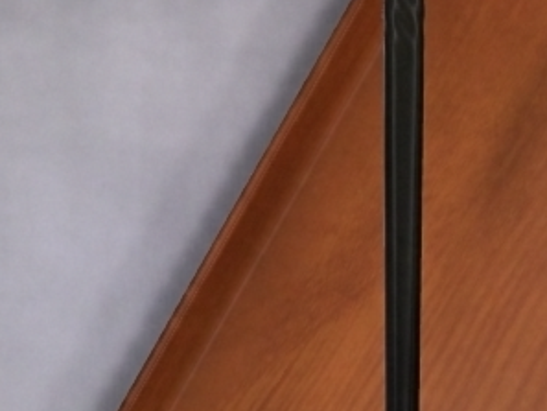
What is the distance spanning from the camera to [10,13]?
0.693ft

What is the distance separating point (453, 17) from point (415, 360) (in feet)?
0.35

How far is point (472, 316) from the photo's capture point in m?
0.21

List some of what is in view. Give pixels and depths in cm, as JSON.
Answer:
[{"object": "black chopstick", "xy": [406, 69], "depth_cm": 11.0}]

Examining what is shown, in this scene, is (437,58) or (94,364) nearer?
(437,58)

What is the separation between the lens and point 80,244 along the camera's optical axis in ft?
0.71

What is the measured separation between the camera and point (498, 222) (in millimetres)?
202

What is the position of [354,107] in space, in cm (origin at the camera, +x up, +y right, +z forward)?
(2.4, 2.0, 20.2)

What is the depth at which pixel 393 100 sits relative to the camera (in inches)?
4.39

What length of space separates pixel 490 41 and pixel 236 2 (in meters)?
0.06

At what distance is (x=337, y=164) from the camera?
20.5 centimetres

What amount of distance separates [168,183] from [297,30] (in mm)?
49

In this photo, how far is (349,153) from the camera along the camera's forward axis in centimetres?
20.4

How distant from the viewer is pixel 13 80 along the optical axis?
0.700ft

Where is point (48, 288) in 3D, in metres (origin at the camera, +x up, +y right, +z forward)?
(-0.021, -0.056, 0.219)

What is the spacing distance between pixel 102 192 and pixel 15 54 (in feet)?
0.13
